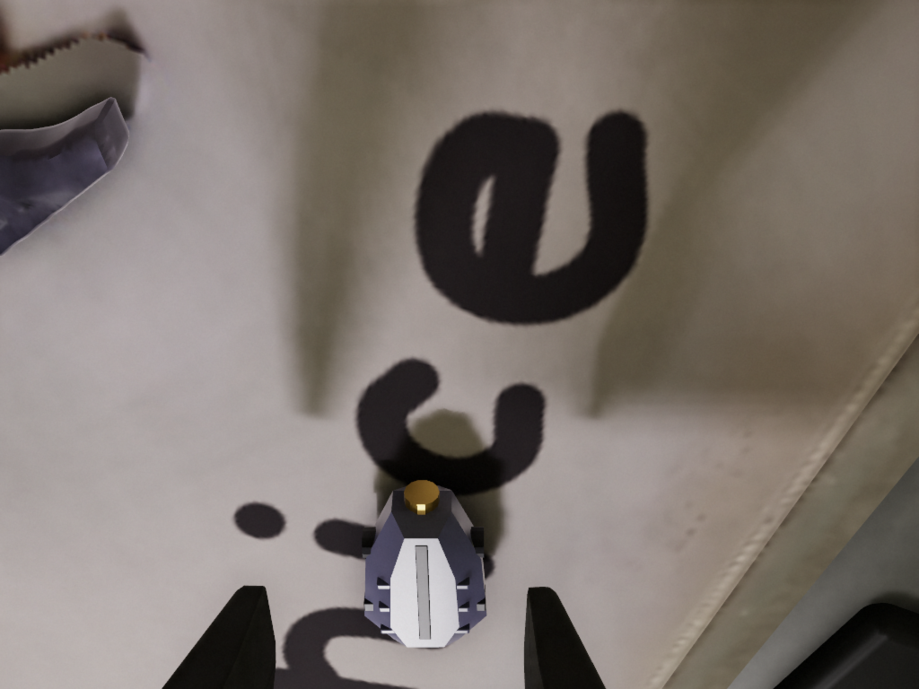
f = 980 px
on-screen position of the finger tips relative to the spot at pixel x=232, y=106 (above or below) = below
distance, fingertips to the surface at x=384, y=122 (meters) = 0.062
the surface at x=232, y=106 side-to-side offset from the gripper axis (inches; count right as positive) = -0.7
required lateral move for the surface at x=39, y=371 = left
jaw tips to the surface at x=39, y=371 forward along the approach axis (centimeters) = 2.0
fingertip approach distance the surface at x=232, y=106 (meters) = 0.020
